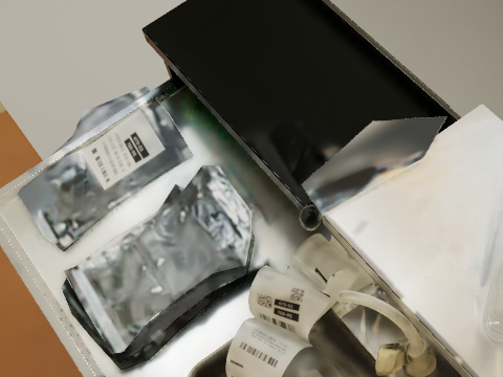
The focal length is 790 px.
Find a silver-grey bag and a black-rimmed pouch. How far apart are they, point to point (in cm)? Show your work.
Silver-grey bag: at (195, 227), depth ≈ 150.2 cm
Black-rimmed pouch: at (149, 336), depth ≈ 142.3 cm
Gap across the image ≈ 21.9 cm
Depth gap = 150.2 - 142.3 = 7.9 cm
Distance = √(gap across the image² + depth gap²) = √(21.9² + 7.9²) = 23.3 cm
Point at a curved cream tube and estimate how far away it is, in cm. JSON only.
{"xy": [372, 302], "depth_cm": 116.4}
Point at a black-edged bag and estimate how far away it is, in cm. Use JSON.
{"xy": [154, 349], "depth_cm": 141.5}
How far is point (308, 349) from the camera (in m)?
1.487
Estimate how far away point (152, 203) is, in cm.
156.0
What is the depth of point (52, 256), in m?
1.543
